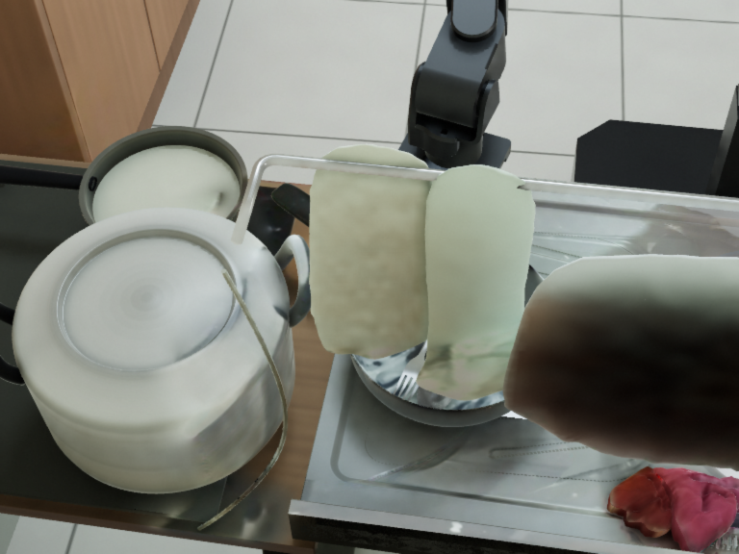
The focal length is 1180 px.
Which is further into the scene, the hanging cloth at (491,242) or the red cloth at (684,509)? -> the red cloth
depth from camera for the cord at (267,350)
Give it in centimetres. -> about 94.6 centimeters
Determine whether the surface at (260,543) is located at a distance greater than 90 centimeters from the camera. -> yep
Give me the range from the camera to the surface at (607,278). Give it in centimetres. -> about 83.0 centimeters
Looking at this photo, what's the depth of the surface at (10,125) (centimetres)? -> about 230.4 centimeters
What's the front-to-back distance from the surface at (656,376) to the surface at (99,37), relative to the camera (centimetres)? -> about 144.4 centimeters
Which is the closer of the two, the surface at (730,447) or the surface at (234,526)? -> the surface at (730,447)
